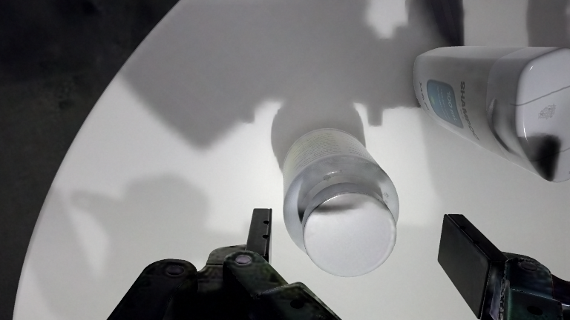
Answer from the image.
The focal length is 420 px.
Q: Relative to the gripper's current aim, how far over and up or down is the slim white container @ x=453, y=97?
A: 0.051 meters to the right, then 0.048 meters up
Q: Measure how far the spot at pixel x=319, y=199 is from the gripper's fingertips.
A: ~0.018 meters
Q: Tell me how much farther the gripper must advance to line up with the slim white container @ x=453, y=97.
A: ~0.037 meters
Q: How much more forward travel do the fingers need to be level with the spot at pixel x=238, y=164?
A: ~0.100 meters
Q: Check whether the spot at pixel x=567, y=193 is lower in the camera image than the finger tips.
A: no
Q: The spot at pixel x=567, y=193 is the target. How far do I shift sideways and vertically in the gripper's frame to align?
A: 0.160 meters to the right, then 0.024 meters down
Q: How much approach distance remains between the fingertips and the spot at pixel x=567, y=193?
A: ~0.100 meters
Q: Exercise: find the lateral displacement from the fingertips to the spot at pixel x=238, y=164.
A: 0.057 meters to the left
